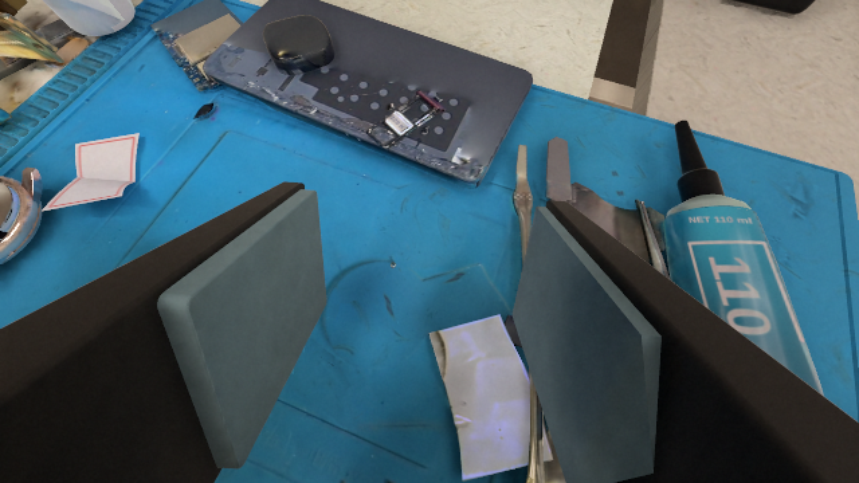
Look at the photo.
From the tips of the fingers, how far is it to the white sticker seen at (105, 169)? I'd put it at 17.1cm.
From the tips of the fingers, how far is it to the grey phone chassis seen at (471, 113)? I'd put it at 11.1cm.
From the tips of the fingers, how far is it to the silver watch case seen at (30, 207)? I'd put it at 17.7cm.
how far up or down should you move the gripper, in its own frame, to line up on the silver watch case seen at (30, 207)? Go 1.1cm down.
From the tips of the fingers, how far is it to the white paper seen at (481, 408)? I'd put it at 6.9cm.
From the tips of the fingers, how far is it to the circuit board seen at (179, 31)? I'd put it at 21.9cm.
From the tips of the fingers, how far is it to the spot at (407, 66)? I'd put it at 13.7cm.
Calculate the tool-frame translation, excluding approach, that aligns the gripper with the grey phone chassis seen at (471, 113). Move the gripper 2.0cm right and 2.3cm up.
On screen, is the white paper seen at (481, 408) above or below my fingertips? The white paper seen at (481, 408) appears below the fingertips in the image.
